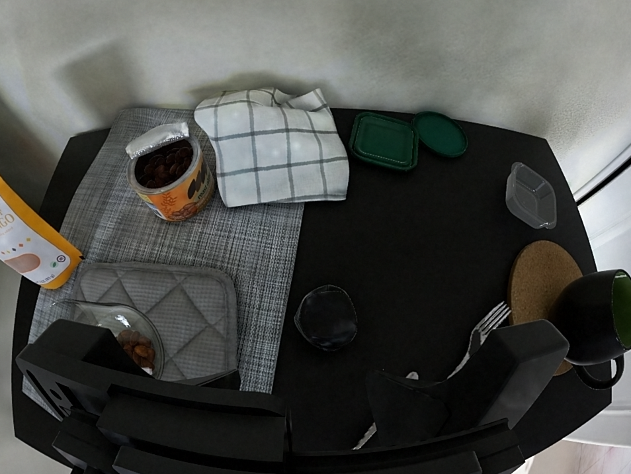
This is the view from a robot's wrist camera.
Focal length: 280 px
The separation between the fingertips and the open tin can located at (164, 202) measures 21 cm.
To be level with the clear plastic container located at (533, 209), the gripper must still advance 21 cm.
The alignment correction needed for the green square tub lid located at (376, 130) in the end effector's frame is 10 cm to the right and 13 cm up.
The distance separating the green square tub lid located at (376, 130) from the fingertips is 32 cm.
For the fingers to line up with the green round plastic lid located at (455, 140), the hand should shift 22 cm to the right.
